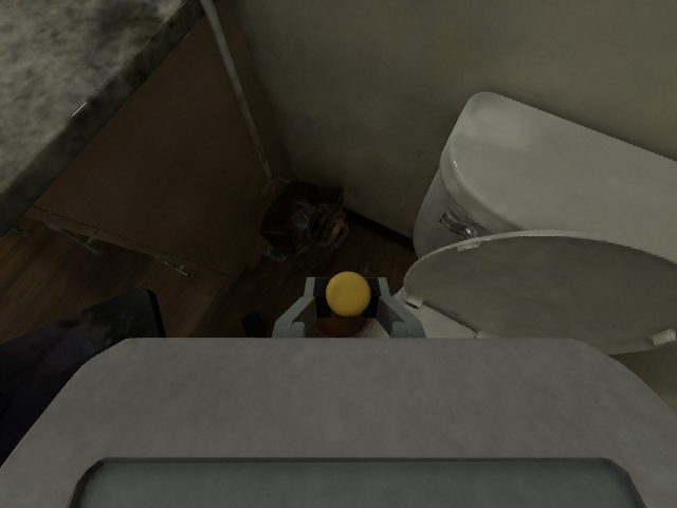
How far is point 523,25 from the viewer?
1.010ft

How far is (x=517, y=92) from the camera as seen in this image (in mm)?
376

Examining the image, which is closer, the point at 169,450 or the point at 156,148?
the point at 169,450

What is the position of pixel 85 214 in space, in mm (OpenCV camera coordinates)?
(-443, -69, 411)

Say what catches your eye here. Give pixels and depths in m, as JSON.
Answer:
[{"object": "long thin pole", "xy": [215, 28], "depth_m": 0.412}, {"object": "rubbish", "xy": [302, 239], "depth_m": 0.829}]

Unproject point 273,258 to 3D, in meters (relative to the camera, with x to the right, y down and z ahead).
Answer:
(-0.306, 0.022, 1.106)

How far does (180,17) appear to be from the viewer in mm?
374

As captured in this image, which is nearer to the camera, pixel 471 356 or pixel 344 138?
pixel 471 356

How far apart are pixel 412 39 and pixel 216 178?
548 millimetres

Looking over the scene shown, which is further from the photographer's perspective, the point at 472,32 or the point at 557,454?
the point at 472,32

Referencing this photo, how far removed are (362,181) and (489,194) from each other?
1.792 ft

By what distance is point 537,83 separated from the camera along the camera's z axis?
0.353 meters

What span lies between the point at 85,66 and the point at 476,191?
0.588 meters

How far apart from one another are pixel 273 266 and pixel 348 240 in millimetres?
389

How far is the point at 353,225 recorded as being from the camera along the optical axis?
119.2 centimetres

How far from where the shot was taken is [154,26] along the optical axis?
1.171ft

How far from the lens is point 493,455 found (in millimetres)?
65

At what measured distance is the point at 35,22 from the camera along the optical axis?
0.363 m
